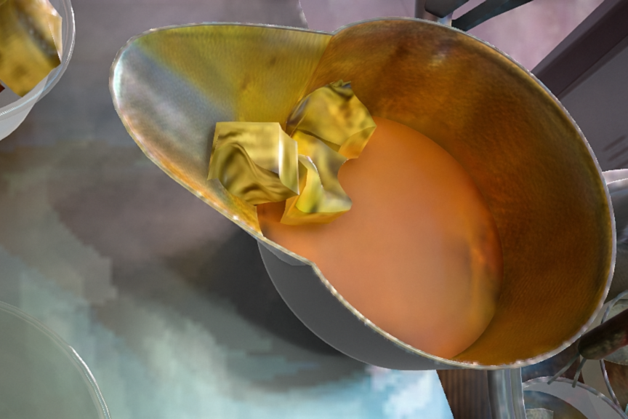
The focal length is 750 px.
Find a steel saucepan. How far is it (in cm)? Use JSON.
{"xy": [498, 181], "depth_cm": 50.8}
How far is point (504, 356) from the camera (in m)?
0.413
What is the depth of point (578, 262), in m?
0.444
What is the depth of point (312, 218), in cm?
45.1
